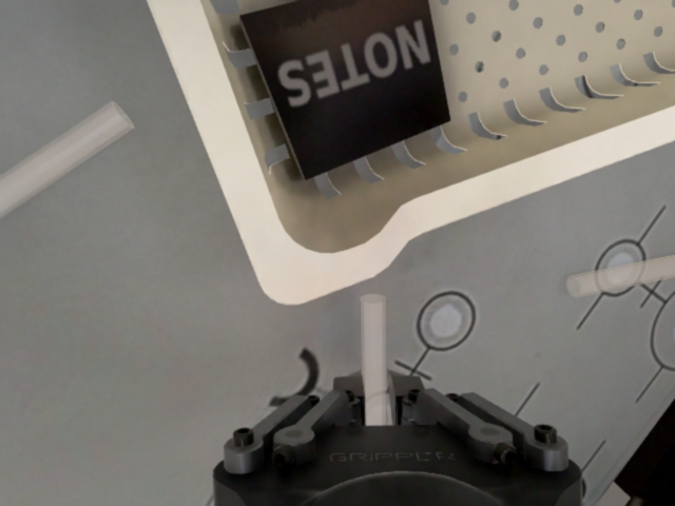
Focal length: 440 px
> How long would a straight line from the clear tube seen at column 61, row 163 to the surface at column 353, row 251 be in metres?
about 0.126 m
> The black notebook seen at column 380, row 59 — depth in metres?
about 0.187 m
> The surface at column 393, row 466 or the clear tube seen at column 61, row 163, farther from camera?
the clear tube seen at column 61, row 163
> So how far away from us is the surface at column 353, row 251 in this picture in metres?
about 0.139 m
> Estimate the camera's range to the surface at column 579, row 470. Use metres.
about 0.107 m
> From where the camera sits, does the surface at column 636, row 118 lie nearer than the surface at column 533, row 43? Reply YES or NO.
YES
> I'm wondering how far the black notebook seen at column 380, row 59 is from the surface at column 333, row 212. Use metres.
about 0.071 m
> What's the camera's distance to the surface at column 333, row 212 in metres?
about 0.173 m
